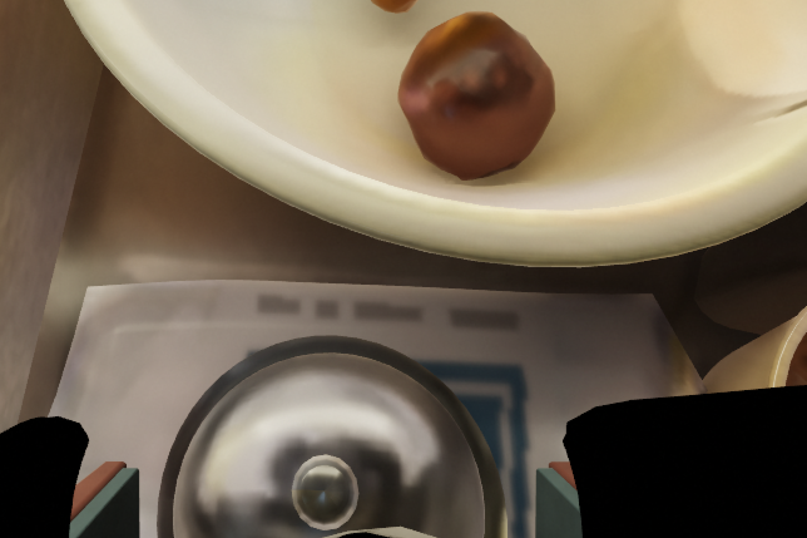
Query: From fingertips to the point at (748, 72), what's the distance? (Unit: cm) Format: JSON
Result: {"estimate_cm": 18.5}
